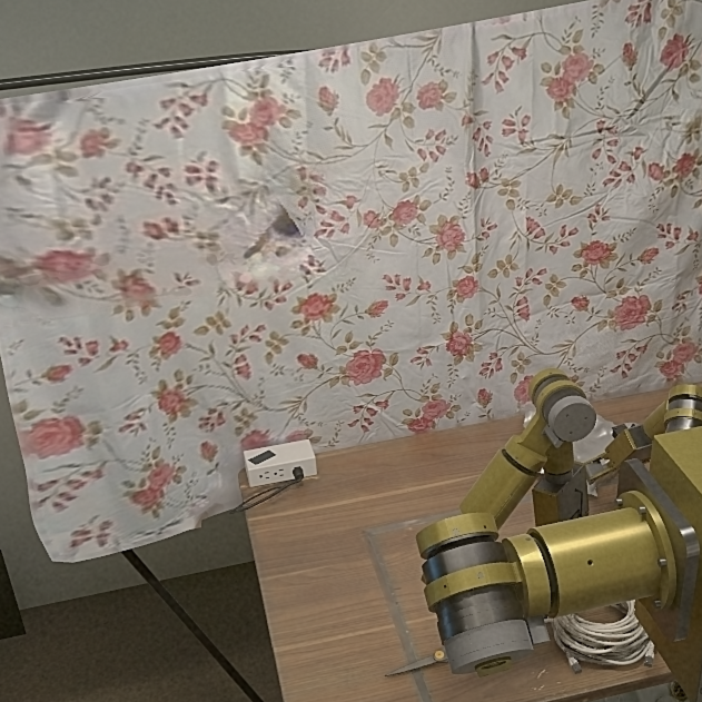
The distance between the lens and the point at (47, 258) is 1.85 meters.
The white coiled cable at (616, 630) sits 1.66 meters from the camera.
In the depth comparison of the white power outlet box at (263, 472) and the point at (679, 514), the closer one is the point at (679, 514).
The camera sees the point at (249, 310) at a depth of 2.01 meters.
